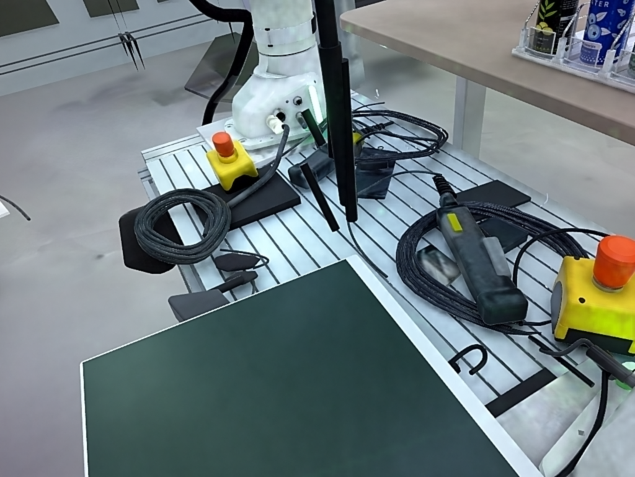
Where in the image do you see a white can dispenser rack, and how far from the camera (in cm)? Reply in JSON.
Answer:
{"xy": [531, 49], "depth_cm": 71.8}

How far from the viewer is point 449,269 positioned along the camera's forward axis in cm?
59.4

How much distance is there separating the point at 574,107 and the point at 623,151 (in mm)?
1850

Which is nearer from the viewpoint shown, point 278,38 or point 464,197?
point 464,197

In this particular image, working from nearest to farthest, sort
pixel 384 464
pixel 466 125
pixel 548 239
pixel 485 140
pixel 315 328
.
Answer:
1. pixel 384 464
2. pixel 315 328
3. pixel 548 239
4. pixel 466 125
5. pixel 485 140

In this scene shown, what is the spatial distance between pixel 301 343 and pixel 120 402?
0.593 feet

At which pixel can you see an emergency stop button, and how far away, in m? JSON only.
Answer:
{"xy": [229, 175], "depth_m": 0.755}

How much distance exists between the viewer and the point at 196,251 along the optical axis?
649 mm

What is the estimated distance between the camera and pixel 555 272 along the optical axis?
0.578 m

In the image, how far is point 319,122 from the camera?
3.007 feet

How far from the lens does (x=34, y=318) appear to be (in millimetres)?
1718

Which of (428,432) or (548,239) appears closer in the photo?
(428,432)

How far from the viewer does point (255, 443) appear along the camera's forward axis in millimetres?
399

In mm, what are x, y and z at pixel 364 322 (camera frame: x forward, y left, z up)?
(488, -49, -87)

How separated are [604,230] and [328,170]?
1.370ft

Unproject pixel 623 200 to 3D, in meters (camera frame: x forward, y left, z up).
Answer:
(1.857, -1.212, 0.151)

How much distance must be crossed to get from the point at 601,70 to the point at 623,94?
50 mm

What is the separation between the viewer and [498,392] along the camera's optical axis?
46.1cm

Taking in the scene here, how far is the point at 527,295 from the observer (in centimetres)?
55.3

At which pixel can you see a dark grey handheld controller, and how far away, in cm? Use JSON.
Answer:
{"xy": [494, 271], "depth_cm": 53.1}
